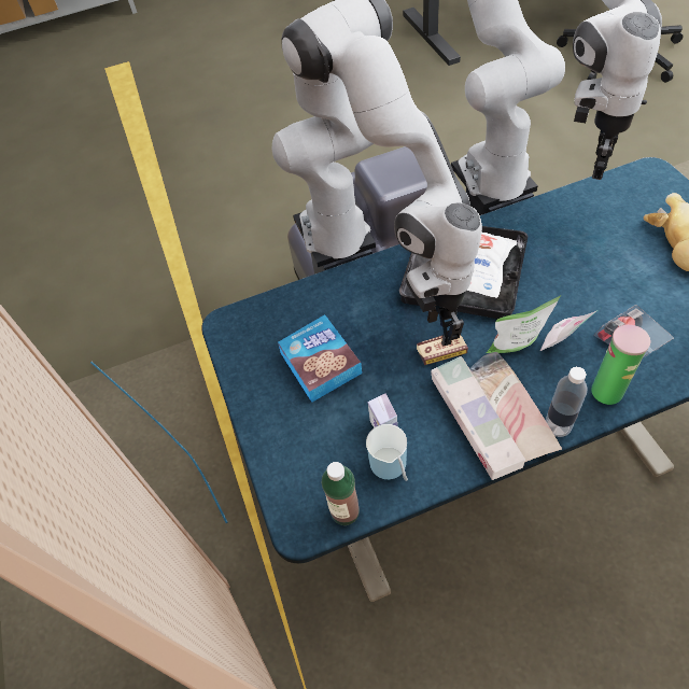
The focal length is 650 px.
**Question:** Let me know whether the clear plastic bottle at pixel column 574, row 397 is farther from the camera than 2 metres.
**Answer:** No

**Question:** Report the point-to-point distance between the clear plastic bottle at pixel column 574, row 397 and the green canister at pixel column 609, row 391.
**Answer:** 0.18 metres

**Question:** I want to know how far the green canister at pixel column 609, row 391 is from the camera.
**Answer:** 1.41 metres

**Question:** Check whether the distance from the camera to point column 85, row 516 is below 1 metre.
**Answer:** Yes

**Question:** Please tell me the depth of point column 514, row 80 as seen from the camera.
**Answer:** 1.55 metres

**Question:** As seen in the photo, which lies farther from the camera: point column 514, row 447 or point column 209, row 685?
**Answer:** Point column 514, row 447

